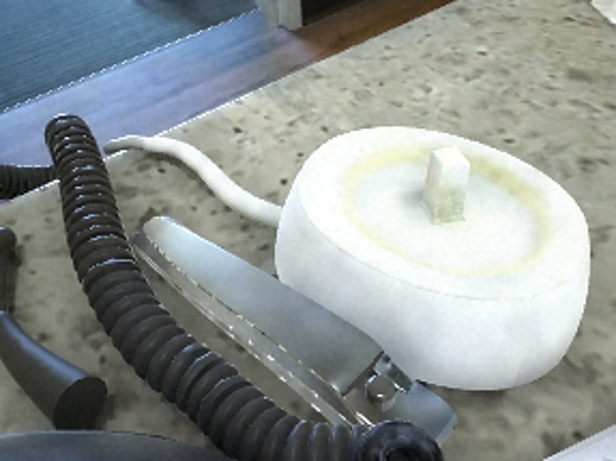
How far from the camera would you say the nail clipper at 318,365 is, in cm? It's roughly 11.4 centimetres from the lens.
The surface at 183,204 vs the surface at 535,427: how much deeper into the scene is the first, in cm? The surface at 183,204 is 3.9 centimetres farther back.
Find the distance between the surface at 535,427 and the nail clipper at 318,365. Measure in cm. Roughly 4.0 centimetres in a straight line.
